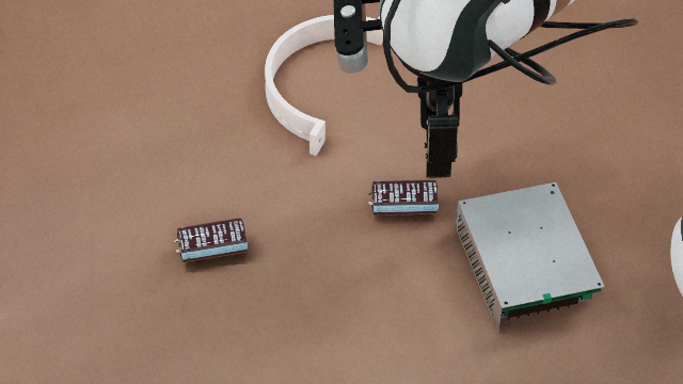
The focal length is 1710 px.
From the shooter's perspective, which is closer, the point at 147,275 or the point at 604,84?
the point at 147,275

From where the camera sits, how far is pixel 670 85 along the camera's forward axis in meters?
1.748

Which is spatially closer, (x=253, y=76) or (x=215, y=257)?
(x=215, y=257)

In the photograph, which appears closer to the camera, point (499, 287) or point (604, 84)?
point (499, 287)

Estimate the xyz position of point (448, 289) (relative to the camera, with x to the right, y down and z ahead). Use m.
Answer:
(0.098, 0.090, 1.569)

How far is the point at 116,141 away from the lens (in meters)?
1.685

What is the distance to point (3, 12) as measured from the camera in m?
1.804

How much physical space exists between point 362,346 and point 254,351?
9.6 cm

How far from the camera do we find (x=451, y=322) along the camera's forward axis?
5.066 feet

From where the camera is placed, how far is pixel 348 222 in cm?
162.0

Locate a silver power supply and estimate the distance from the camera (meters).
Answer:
(555, 264), 1.539 meters

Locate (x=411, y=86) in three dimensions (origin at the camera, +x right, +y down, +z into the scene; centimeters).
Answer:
(5.2, -7.9, 128.3)

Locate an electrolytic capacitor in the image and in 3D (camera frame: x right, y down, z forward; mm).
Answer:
(209, 243), at (-121, 47, 1565)

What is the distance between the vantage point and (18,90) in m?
1.729

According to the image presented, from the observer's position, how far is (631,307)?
1.558 m

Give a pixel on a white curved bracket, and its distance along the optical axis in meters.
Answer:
(299,37), 1.761 meters

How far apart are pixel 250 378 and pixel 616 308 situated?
340 millimetres

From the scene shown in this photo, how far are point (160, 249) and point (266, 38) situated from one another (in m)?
0.298

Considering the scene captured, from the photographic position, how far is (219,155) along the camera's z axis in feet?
5.494

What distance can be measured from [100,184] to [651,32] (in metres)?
0.600

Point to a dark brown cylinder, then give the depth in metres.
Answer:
(411, 195), 1.604 metres
